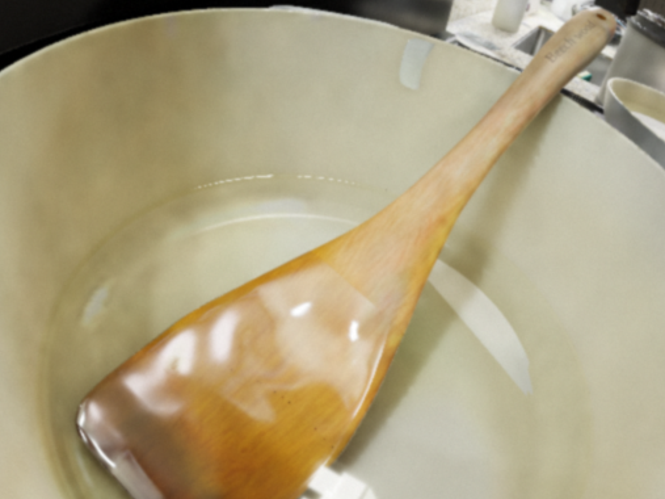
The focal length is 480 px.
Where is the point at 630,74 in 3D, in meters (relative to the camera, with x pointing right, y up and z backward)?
(0.453, 0.278, -0.614)

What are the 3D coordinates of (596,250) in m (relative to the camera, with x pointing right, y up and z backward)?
(0.116, 0.001, -0.190)

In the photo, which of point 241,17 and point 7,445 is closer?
point 7,445

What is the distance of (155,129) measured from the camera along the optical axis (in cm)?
20.0

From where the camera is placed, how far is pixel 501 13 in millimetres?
1037

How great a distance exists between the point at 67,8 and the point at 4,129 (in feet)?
0.218

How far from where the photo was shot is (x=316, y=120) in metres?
0.242

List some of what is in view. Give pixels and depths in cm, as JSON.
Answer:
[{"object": "wooden utensil", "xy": [333, 315], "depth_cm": 16.7}]

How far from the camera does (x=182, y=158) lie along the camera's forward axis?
22.0 cm

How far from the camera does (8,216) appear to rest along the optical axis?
0.432 ft

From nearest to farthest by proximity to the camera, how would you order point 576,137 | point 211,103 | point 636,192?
1. point 636,192
2. point 576,137
3. point 211,103

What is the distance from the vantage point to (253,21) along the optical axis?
20.0cm

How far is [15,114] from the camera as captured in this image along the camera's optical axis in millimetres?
128

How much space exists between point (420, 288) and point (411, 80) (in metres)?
0.113

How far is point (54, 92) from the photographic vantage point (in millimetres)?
145

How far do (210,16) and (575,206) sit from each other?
7.16 inches

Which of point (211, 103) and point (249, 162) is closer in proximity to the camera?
point (211, 103)

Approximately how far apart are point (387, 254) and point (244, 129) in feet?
0.355
